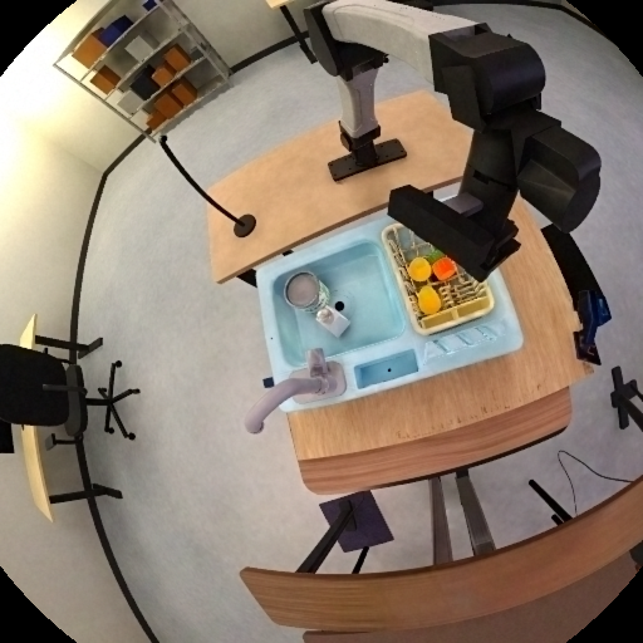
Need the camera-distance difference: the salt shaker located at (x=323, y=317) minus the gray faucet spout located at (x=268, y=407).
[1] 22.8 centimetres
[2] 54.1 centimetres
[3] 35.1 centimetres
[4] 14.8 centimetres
4
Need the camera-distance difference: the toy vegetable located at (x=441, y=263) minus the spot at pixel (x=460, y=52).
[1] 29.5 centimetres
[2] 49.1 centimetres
1
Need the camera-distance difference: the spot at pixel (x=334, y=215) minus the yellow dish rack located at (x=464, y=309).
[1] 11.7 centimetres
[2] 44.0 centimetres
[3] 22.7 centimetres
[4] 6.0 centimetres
3
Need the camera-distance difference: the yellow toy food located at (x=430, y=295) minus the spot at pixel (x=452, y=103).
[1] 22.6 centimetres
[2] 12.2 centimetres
1
